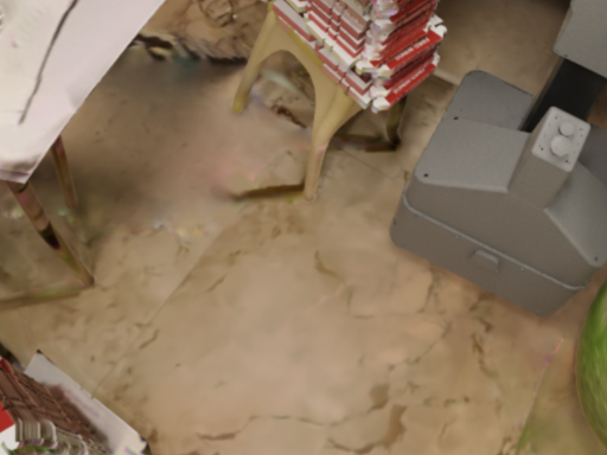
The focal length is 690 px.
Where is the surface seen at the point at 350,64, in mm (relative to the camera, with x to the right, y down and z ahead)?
(94, -328, 1358)

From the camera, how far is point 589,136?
5.634 feet

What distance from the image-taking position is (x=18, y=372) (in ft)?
3.730

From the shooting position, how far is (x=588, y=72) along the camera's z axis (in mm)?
1304

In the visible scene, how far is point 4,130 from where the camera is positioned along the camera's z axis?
0.926 metres

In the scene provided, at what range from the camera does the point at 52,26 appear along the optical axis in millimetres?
1034

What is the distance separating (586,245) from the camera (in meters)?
1.403

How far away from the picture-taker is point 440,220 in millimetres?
1570

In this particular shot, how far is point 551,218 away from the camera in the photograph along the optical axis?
4.445 ft

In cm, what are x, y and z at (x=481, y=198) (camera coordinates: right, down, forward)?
(37.5, -5.6, 141.8)

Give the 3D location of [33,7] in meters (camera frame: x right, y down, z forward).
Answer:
(-0.459, -0.356, 1.057)

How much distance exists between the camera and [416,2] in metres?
1.317
